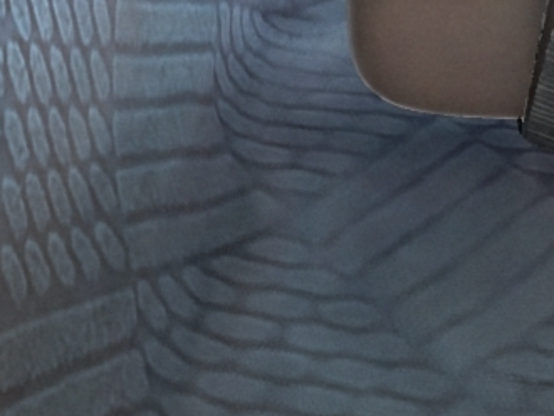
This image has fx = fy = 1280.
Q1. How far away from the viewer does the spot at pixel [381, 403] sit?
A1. ~11.0 in.

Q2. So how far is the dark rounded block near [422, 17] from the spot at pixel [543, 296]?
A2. ~2.7 in.

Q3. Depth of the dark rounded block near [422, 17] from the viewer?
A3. ~11.4 in.

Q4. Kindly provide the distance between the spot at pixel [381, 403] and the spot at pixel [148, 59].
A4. ~3.7 in.

